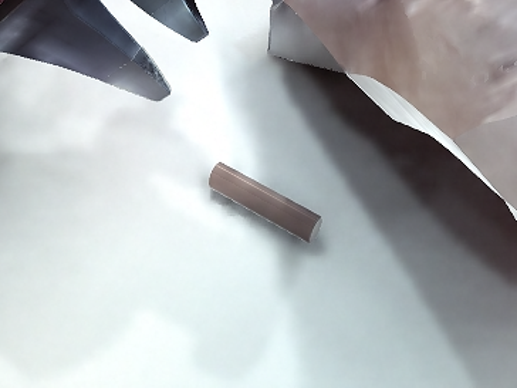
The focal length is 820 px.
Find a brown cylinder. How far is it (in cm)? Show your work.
Pixel: (243, 195)
Edges: (211, 172), (317, 231)
Span in pixels = sqrt((317 - 211)^2 + (231 - 172)^2) = 121 px
Real span ≈ 5.8 cm
Depth = focal length * real span / span in pixels = 820 * 5.8 / 121 = 39.3 cm
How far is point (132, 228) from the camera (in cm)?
39.5
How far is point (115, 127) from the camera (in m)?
0.444
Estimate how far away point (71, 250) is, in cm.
38.4
